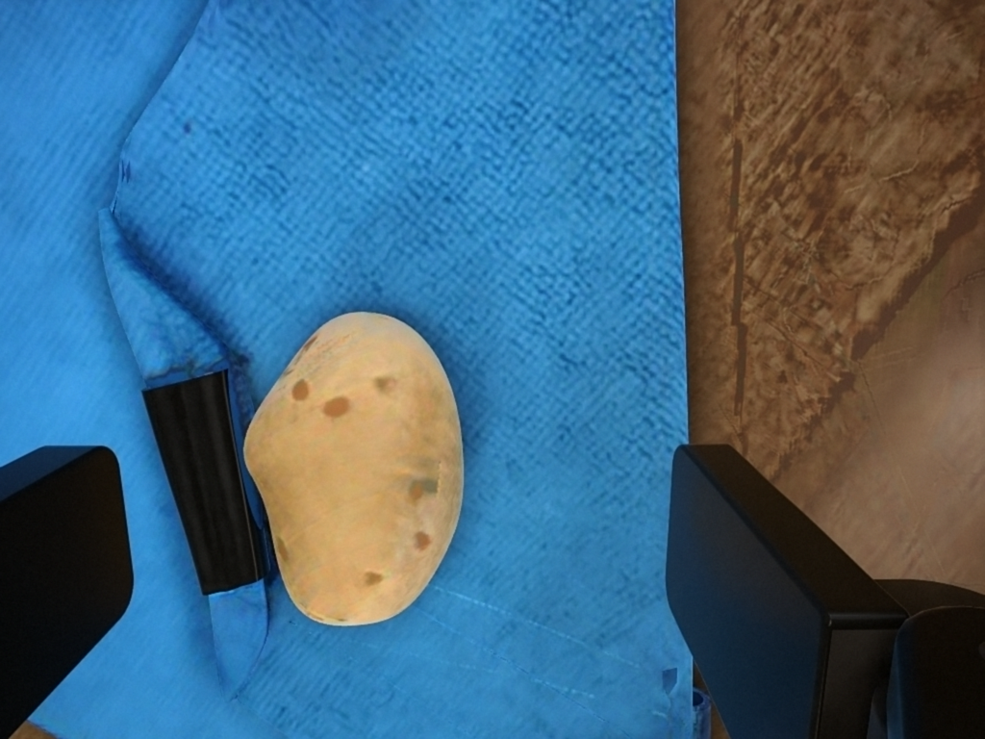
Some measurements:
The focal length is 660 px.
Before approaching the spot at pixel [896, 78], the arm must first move 9.5 cm to the right and 6.3 cm up.
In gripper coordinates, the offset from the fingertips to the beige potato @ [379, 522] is 0.7 cm to the left, 1.5 cm down and 2.0 cm forward.
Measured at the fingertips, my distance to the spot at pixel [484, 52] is 8.6 cm.
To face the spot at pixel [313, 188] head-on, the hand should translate 2.4 cm to the left and 4.1 cm up.
